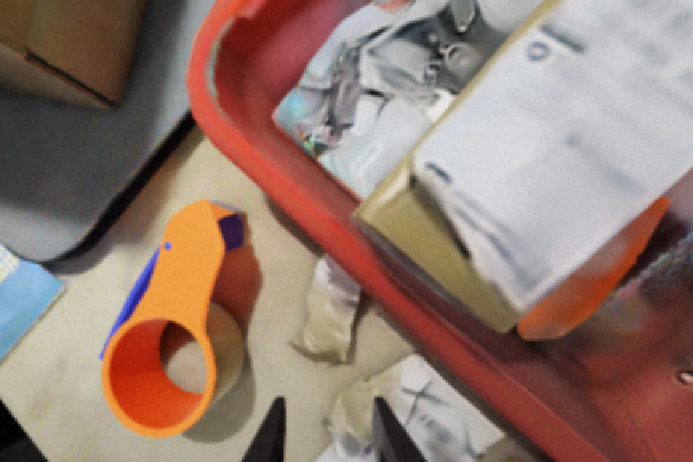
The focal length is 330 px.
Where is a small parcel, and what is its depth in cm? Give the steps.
Location: (601, 126)
Edge pixels: (508, 39), (662, 193)
Apparent size = √((662 - 508)² + (193 - 39)²) = 218 px
Real size ≈ 7.4 cm
Depth = focal length · real size / apparent size = 330 · 7.4 / 218 = 11.2 cm
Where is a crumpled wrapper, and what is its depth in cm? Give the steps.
Location: (341, 293)
Edge pixels: (305, 302), (352, 320)
Apparent size = √((352 - 305)² + (320 - 302)²) = 50 px
Real size ≈ 3.7 cm
Depth = focal length · real size / apparent size = 330 · 3.7 / 50 = 24.4 cm
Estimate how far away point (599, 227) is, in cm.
11.4
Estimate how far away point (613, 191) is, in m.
0.113
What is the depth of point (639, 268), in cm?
22.5
